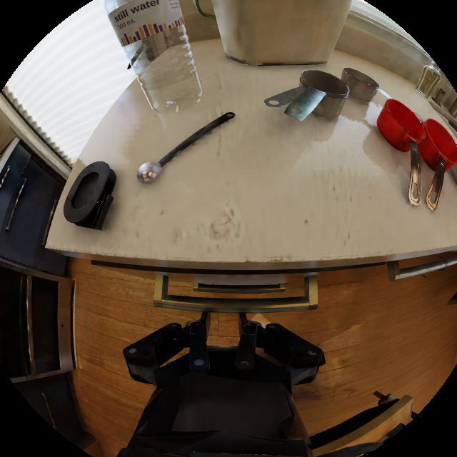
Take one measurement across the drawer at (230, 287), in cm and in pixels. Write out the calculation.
Physical size ≈ 17.0 cm
Opposite edges: (192, 287), (285, 287)
Size in the image = 285 − 192 = 93 px
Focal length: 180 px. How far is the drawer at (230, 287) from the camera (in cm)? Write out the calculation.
Depth = focal length × physical size ÷ size in the image = 180 × 17.0 ÷ 93 = 32.9 cm
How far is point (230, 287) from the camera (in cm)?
31.8
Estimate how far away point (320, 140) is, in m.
0.14
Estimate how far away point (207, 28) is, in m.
0.30
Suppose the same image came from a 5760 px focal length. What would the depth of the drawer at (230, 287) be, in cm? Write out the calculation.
Depth = focal length × physical size ÷ size in the image = 5760 × 17.0 ÷ 93 = 1052.9 cm
